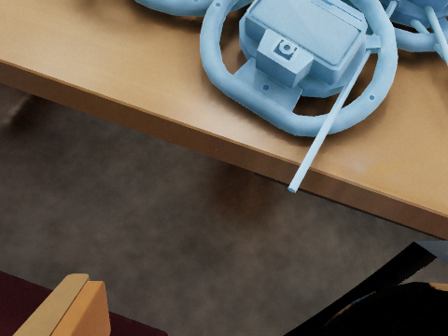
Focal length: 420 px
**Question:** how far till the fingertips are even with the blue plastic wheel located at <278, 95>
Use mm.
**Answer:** 144 mm

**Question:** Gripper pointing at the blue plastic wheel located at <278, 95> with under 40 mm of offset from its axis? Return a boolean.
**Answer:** True

